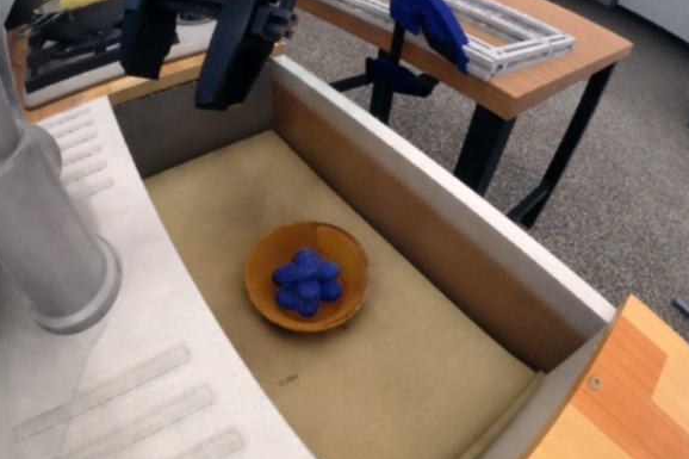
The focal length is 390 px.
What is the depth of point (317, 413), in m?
0.20
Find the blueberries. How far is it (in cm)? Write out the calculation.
Location: (293, 293)
Opposite edges: (279, 307), (333, 262)
Span in the image = √((333 - 279)² + (307 - 262)²) = 70 px
True span ≈ 4.5 cm
Distance = focal length · true span / span in the image = 390 · 4.5 / 70 = 25.1 cm
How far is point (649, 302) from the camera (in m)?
0.78
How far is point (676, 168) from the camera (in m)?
1.30
